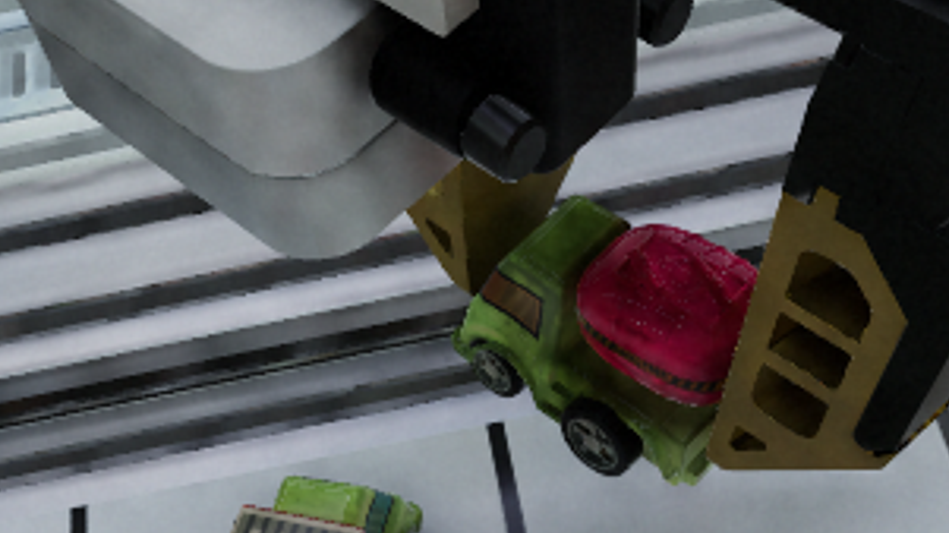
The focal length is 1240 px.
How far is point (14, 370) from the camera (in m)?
0.313
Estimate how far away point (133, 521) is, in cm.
28.7
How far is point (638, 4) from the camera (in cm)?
9.5
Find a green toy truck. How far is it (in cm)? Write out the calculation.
Pixel: (619, 392)
Opposite edges: (567, 447), (642, 224)
Size in pixels = sqrt((642 - 567)^2 + (447 - 224)^2) = 235 px
Physical size: about 3.8 cm
Depth = focal length * physical size / size in pixels = 1240 * 3.8 / 235 = 20.1 cm
